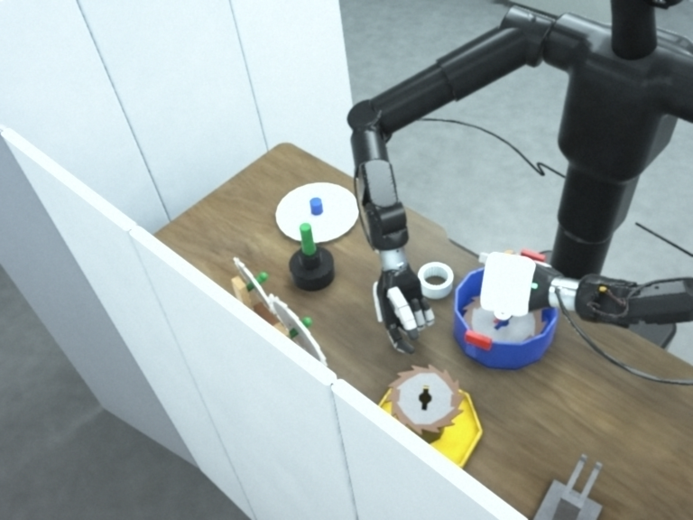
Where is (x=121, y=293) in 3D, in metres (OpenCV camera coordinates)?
(-0.404, 0.061, 1.235)

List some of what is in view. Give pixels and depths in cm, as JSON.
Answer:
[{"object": "small brown-rimmed blade", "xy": [443, 396], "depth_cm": 114.0}, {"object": "grey metal stand", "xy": [586, 508], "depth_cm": 107.5}, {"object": "white ring", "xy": [440, 292], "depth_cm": 136.6}]

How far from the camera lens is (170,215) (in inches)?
79.81

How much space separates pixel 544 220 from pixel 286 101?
1.04 meters

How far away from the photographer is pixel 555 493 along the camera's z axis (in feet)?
3.59

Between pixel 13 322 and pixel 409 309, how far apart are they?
5.803 feet

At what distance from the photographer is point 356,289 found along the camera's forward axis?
1.41 metres

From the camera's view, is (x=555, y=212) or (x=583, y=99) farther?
(x=555, y=212)

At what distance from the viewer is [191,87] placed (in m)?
1.88

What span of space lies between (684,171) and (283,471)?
2128 millimetres

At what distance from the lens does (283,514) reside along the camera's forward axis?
1.47 metres

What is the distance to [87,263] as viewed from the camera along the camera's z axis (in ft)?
4.20

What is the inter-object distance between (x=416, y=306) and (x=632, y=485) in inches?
17.87

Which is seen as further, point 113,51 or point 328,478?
point 113,51

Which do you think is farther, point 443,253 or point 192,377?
point 443,253

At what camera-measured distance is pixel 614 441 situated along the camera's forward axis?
3.789 feet

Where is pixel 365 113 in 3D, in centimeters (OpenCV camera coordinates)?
(3.7, -28.0, 131.6)

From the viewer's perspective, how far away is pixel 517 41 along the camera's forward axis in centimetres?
126.2
